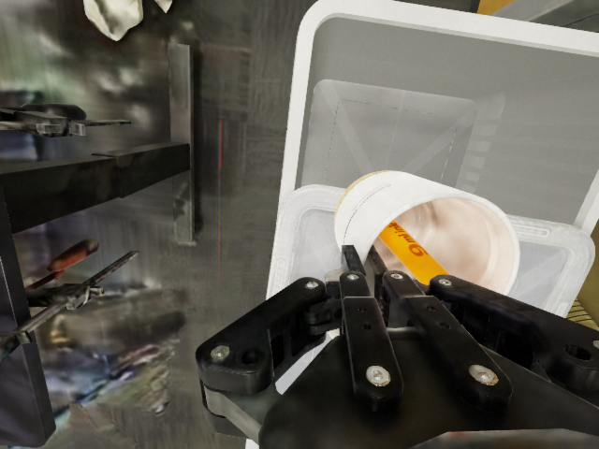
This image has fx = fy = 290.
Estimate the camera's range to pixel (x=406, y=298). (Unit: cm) 10.2 centimeters
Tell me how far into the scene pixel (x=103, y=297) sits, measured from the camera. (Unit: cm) 117.7 centimeters
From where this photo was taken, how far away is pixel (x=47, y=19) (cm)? 86.0 centimeters
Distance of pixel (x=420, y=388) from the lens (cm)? 7.4 centimeters
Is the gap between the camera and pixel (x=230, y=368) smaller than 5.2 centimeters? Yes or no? no
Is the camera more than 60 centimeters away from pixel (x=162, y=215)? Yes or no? yes
